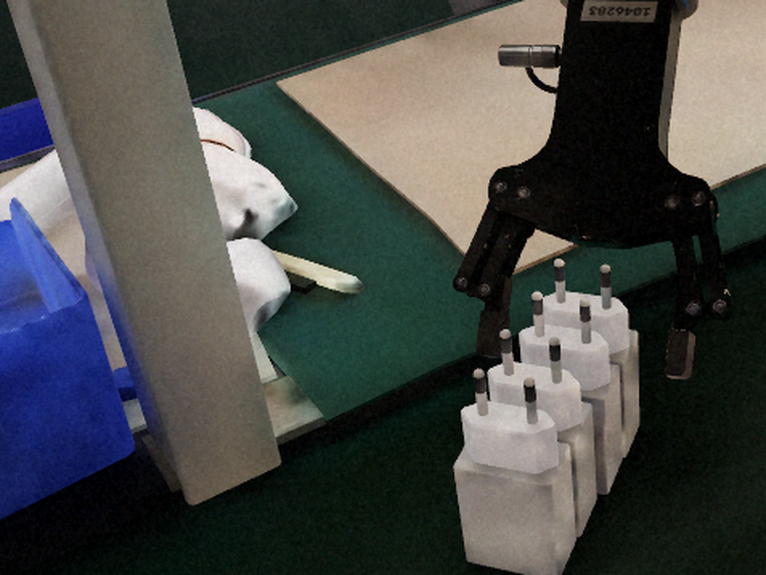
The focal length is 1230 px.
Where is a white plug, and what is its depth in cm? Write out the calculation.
Position in the image: (521, 500)
Endpoints: (454, 479), (571, 471)
Apparent span = sqrt((571 - 454)**2 + (479 - 471)**2) = 117 px
Physical span ~ 4.2 cm
Depth = focal length * physical span / apparent span = 1230 * 4.2 / 117 = 44.2 cm
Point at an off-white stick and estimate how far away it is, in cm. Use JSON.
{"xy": [304, 269], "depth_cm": 61.5}
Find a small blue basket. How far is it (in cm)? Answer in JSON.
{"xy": [45, 387], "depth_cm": 47.5}
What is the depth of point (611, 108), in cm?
49.0
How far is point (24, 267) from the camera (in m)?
0.621
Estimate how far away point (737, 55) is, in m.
0.761
